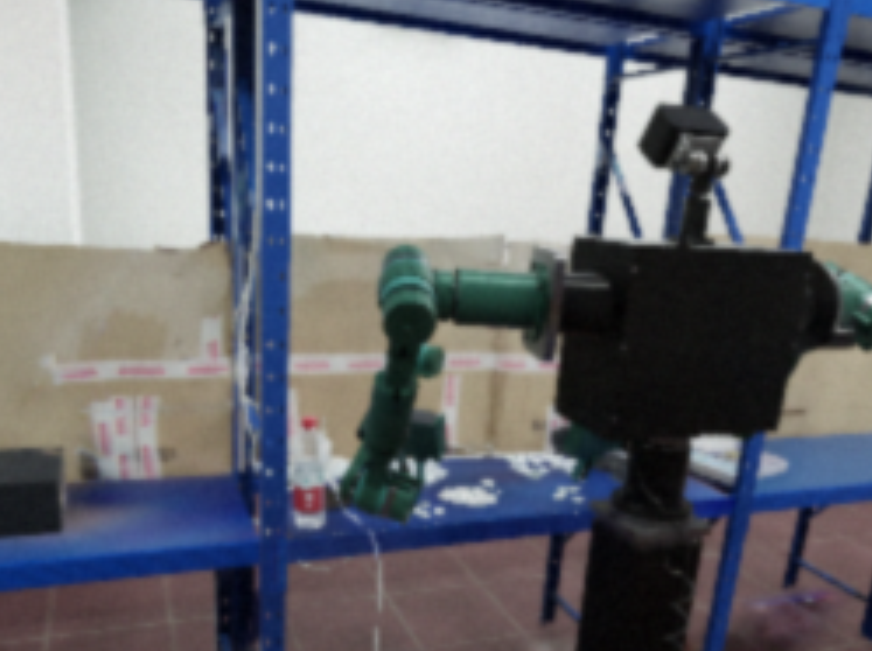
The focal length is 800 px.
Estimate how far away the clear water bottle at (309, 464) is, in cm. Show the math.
Actual span ≈ 20.1 cm
Edge pixels: (309, 430), (309, 527)
Span in the image = 527 - 430 = 97 px
Distance = focal length × actual span / span in the image = 800 × 20.1 / 97 = 165.8 cm
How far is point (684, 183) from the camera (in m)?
2.116
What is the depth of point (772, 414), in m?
1.265
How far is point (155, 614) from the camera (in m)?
2.859
